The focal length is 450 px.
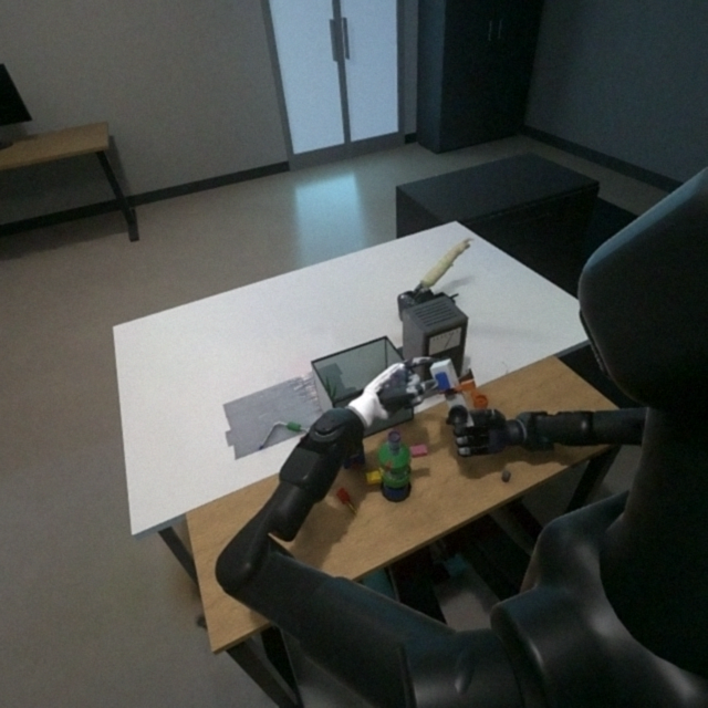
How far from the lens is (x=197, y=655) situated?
4.618 ft

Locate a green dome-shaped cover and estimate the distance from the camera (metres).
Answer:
(398, 462), 0.842 metres

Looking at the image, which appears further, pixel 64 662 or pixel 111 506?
pixel 111 506

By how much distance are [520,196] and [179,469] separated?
6.043 feet

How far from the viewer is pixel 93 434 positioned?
2.115m

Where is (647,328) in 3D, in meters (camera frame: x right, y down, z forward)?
(0.167, -0.015, 0.253)

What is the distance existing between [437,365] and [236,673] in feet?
4.029

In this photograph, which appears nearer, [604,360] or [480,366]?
[604,360]

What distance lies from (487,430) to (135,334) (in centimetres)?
112.4

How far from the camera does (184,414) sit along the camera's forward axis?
1153mm

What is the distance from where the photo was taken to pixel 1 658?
1.444 m

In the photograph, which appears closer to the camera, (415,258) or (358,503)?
(358,503)

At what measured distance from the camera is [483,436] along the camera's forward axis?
84.6cm

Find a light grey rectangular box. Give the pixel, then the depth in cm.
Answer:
[447,372], 76.9 cm

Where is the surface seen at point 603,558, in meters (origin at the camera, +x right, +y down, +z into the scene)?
(0.216, 0.177, 0.386)

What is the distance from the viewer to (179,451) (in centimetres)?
106.5

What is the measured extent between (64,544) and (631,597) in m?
1.982

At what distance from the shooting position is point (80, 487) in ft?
6.241

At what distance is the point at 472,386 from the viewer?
0.773m
